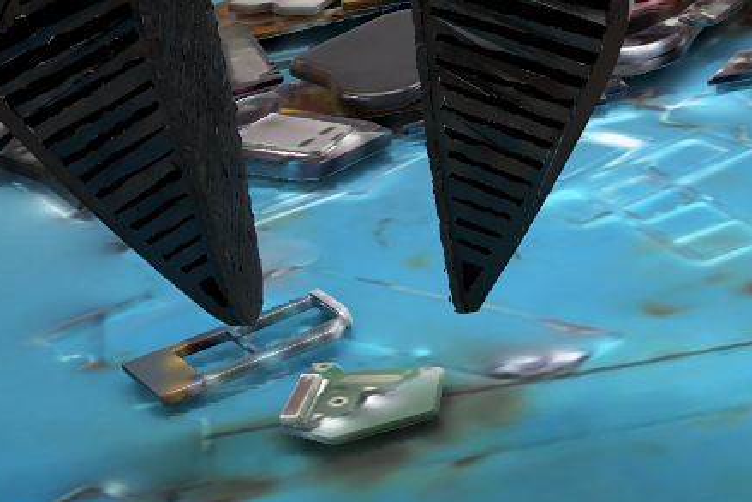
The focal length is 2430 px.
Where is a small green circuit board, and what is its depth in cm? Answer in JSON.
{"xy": [312, 405], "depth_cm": 33.4}
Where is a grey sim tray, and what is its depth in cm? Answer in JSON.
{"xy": [146, 369], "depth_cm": 35.0}
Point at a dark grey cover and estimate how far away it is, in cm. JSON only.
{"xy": [386, 45], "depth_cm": 45.2}
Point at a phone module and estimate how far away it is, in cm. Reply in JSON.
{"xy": [348, 139], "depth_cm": 41.8}
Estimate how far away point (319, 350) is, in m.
0.356
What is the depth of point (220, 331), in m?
0.358
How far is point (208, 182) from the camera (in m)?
0.317
